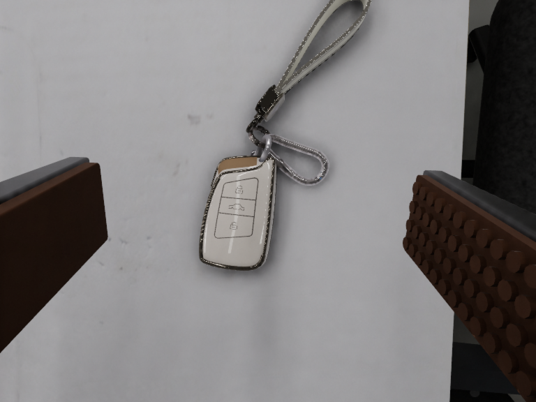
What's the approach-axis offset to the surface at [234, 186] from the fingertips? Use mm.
roughly 103 mm
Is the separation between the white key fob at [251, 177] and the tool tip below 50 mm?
no
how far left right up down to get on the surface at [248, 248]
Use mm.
left: 7 mm and down: 64 mm
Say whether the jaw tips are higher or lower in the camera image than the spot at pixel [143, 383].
higher
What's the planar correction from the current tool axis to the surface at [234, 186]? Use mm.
left: 15 mm and down: 30 mm
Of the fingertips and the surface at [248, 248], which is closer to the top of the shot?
the fingertips
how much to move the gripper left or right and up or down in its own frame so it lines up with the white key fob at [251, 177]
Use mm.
left: 5 mm and down: 25 mm
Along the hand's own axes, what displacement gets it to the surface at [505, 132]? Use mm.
right: 278 mm, down: 32 mm and forward: 316 mm
